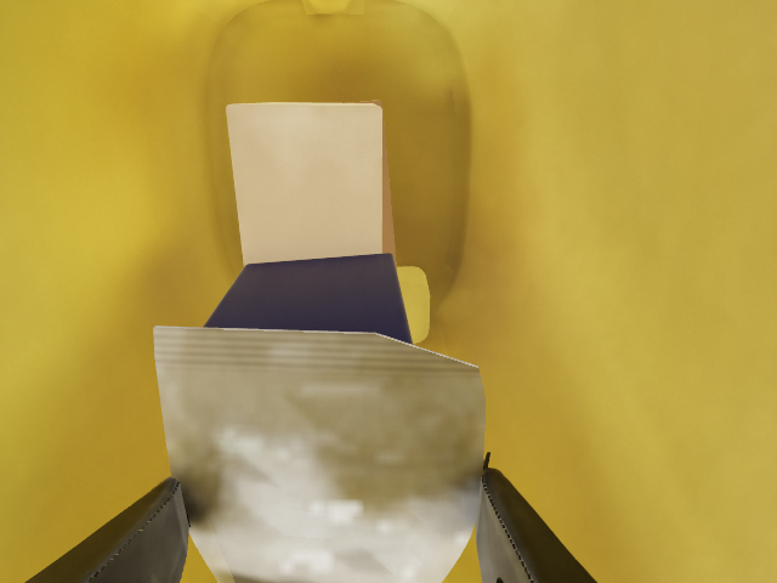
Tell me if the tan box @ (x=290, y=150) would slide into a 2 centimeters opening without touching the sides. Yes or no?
no
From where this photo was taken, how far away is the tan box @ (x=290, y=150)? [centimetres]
17.4
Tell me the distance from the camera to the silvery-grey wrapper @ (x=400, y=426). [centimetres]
8.2
